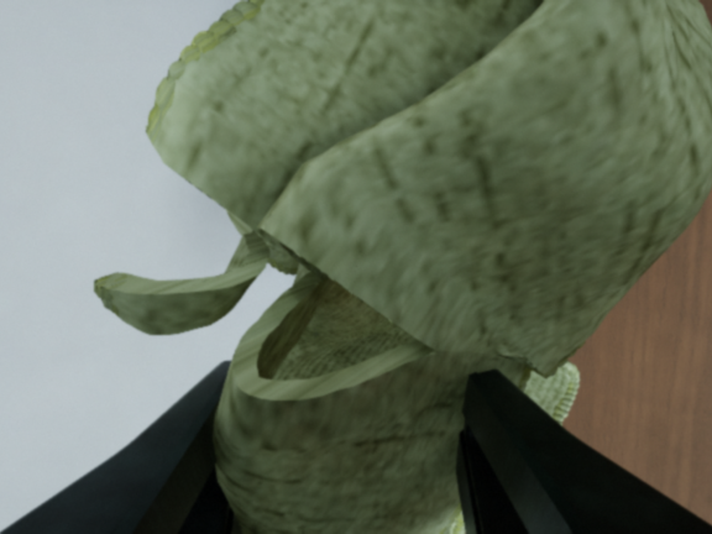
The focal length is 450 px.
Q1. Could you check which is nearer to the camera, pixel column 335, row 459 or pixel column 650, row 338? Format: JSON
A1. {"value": "pixel column 335, row 459"}

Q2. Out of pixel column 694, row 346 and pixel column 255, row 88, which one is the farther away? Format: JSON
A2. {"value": "pixel column 694, row 346"}

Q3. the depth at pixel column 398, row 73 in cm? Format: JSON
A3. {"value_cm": 6.4}

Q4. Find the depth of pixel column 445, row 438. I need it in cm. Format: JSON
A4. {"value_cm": 8.3}

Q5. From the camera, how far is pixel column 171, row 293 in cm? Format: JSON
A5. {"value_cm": 7.0}

